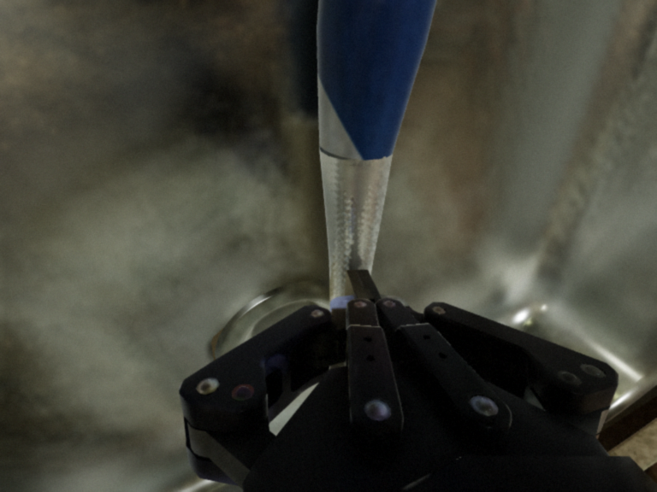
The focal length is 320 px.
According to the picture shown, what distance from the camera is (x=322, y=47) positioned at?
0.115 metres

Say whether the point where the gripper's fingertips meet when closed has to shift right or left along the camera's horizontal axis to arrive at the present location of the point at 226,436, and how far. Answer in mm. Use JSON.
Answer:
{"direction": "left", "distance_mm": 41}

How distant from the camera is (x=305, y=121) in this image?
15.3cm

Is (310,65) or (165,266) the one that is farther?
(165,266)

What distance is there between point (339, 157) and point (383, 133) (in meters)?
0.021

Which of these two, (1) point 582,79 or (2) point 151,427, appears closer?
(1) point 582,79

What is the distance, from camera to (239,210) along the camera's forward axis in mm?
166

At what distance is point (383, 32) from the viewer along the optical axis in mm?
103

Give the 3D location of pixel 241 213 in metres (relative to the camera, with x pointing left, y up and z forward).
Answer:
(0.046, 0.017, 0.168)

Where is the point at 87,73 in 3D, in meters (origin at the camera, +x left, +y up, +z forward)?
(0.085, 0.061, 0.113)

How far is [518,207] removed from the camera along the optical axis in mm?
256

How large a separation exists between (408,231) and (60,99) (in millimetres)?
193

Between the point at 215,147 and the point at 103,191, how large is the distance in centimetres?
5.1

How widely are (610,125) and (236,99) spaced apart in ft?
0.813

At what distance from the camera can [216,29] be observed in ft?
0.393

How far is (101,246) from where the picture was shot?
0.149 meters

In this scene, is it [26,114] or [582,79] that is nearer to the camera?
[26,114]

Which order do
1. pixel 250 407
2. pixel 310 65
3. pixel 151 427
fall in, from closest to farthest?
pixel 250 407
pixel 310 65
pixel 151 427

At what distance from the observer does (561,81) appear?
199 millimetres

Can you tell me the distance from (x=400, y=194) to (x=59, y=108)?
16.9 centimetres

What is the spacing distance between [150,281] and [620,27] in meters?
0.304

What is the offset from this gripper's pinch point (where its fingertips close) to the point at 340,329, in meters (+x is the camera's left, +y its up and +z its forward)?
(0.010, -0.009, -0.054)

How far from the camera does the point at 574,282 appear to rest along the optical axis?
11.69 inches

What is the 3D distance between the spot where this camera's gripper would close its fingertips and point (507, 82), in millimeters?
147

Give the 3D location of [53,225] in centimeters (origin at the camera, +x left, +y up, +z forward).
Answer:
(11.8, 0.9, 13.6)

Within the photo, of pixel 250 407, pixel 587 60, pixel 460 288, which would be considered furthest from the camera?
pixel 460 288

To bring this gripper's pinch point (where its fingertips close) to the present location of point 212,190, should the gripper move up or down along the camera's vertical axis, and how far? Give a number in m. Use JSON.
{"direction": "up", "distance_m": 0.049}
